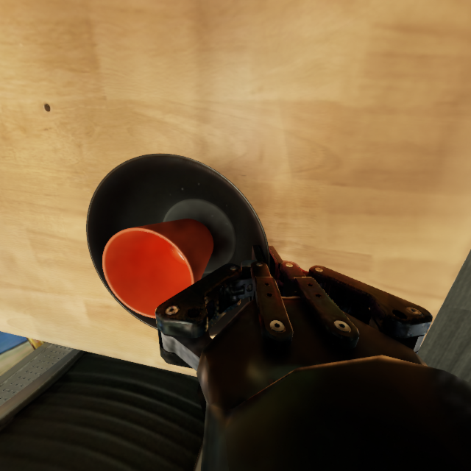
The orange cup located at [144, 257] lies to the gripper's left.
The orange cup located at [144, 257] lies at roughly 18.2 centimeters from the camera.
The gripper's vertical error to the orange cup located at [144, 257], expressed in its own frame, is 0.7 centimeters down.
